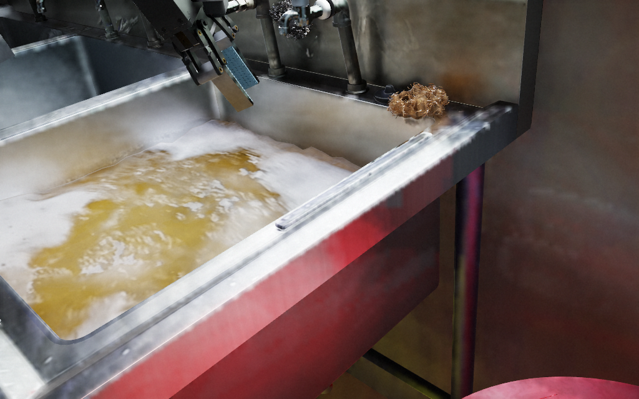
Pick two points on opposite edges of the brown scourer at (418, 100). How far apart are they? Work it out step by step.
Physical span: about 8.0 cm
Edges: (388, 99), (447, 102)
Apparent span = sqrt((447 - 388)^2 + (102 - 99)^2) = 59 px
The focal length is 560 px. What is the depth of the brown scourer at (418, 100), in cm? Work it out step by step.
Depth = focal length * physical span / apparent span = 560 * 8.0 / 59 = 75.9 cm
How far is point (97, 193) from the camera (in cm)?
88.0
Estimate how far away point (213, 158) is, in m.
0.95
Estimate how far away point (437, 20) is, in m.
0.75
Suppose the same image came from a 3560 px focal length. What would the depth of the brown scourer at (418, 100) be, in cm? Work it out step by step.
Depth = focal length * physical span / apparent span = 3560 * 8.0 / 59 = 482.7 cm
